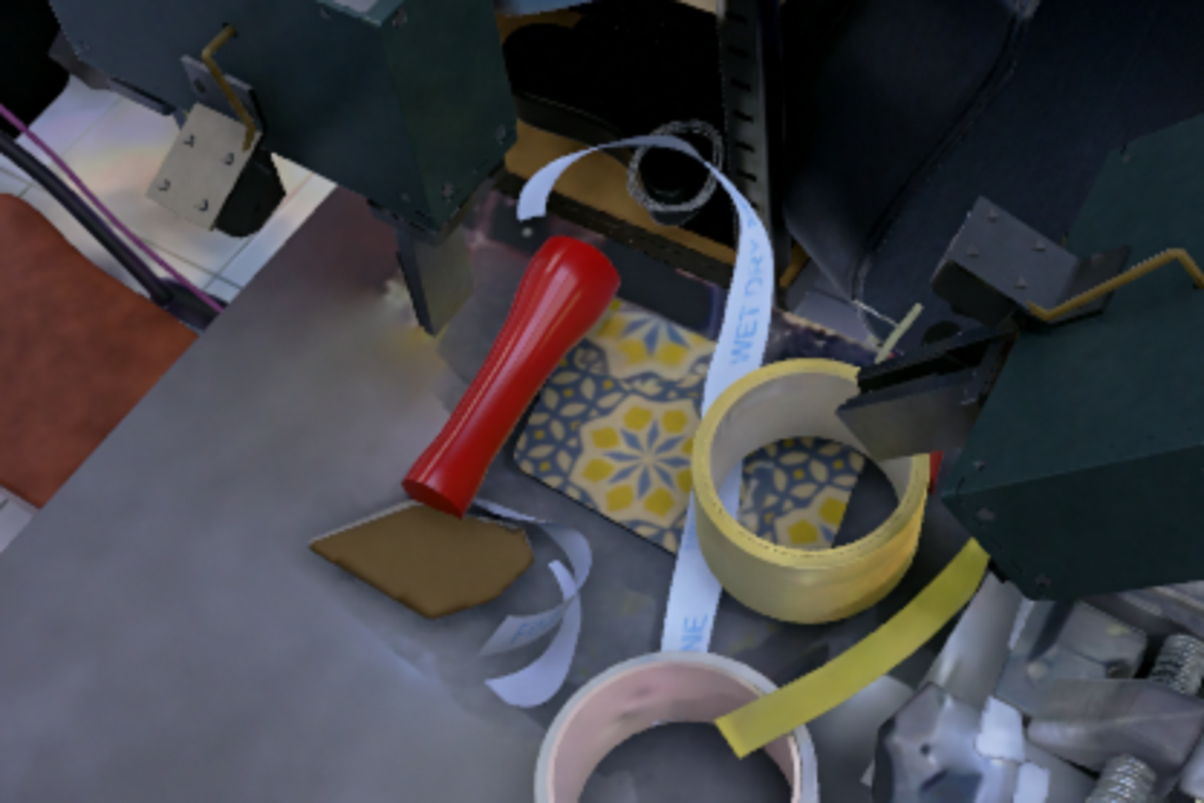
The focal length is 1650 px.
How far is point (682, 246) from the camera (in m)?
1.672
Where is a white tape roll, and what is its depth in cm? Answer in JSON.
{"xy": [602, 697], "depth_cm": 57.2}
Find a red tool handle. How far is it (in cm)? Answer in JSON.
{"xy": [567, 293], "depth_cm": 68.5}
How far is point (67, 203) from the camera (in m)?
1.753
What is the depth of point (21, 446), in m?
1.409
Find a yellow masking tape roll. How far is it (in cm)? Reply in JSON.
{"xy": [757, 576], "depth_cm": 60.1}
